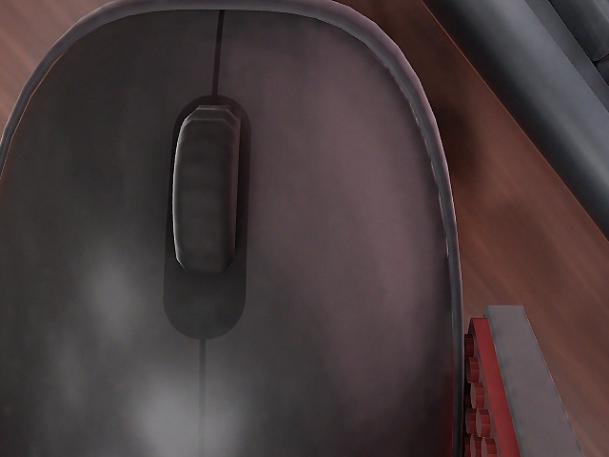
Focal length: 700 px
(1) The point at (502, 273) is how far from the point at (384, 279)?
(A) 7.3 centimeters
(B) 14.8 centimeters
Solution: A
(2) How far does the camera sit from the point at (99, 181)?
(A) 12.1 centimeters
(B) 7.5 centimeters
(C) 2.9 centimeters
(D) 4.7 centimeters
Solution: B
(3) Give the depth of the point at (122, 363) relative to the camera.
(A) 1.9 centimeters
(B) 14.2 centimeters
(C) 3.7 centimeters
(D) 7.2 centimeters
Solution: D
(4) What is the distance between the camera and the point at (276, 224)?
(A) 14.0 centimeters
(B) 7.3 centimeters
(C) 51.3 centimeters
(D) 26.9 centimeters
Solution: B
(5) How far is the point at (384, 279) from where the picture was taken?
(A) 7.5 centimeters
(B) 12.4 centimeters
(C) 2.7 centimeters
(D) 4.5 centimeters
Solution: A
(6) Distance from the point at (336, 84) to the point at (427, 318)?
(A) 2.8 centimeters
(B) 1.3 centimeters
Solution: A
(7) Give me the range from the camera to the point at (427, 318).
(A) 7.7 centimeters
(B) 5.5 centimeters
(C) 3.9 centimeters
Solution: A
